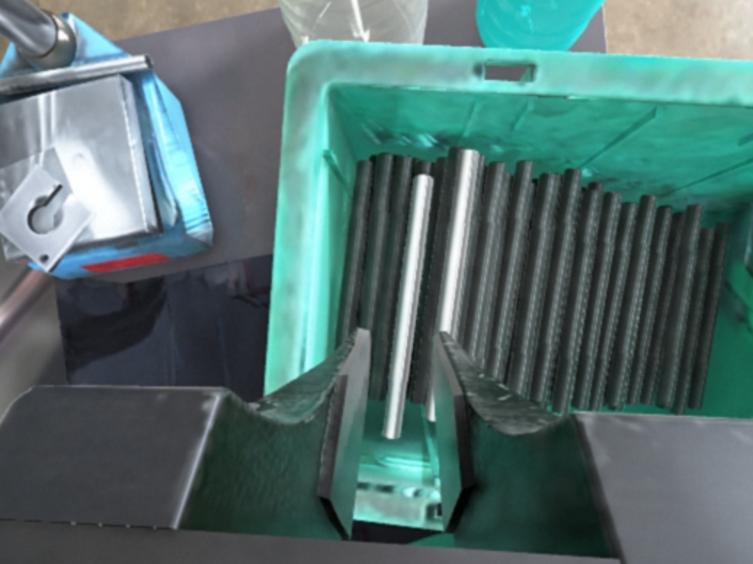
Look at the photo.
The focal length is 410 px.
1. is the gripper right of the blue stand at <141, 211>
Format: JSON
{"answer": true}
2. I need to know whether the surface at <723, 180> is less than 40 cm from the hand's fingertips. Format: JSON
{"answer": true}
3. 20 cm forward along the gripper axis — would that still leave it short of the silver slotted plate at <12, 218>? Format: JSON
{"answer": false}
